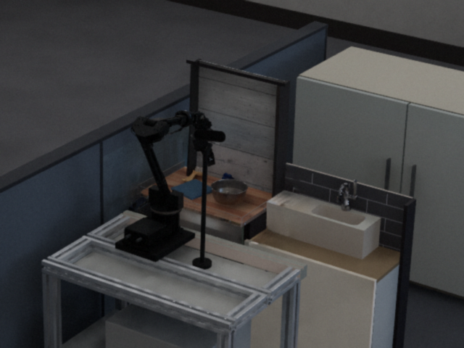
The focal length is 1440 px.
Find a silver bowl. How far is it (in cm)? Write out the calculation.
Location: (228, 188)
Edges: (211, 192), (246, 192)
Size in the image = 246 - 211 = 35 px
Physical size ≈ 11.0 cm
Depth = focal length · physical size / size in the image = 1440 · 11.0 / 35 = 452.6 cm
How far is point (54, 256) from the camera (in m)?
4.25
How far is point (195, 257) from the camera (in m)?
4.35
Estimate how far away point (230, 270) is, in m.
4.28
